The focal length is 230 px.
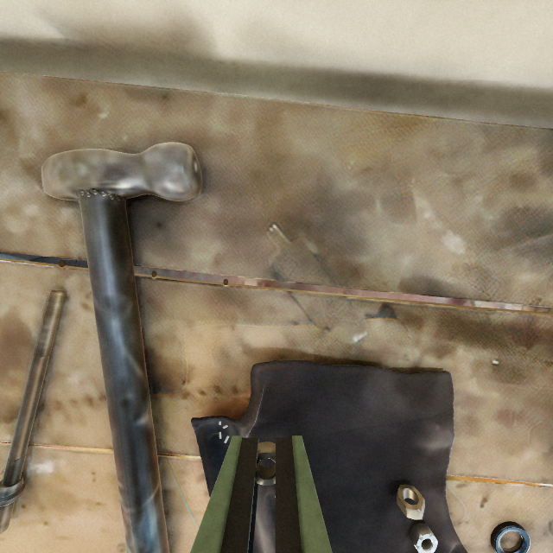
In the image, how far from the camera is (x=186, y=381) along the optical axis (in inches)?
7.07

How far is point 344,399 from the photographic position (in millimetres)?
171

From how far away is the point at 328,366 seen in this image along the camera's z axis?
161 millimetres

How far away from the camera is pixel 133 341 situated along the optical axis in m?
0.157

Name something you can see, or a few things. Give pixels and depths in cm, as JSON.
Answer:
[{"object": "axle nut", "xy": [417, 512], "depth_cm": 16.0}, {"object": "black seal ring", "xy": [498, 530], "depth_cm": 18.6}, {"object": "hammer", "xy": [106, 208], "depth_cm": 14.8}]

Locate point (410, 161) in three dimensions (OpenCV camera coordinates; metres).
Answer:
(0.102, -0.088, 0.173)

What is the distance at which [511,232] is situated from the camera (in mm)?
177

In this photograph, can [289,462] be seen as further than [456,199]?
No

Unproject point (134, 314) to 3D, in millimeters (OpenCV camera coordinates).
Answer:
(-100, 26, 159)

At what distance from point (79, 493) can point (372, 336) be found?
26.7 cm

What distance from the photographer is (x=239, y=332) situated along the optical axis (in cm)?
17.8

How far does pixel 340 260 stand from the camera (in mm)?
176

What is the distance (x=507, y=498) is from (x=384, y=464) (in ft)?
0.370

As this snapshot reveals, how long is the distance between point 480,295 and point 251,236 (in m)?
0.186

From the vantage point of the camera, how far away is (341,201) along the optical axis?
174mm

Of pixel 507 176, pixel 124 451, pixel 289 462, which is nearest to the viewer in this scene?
pixel 289 462

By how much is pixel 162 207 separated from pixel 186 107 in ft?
0.250

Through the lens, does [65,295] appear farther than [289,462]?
Yes
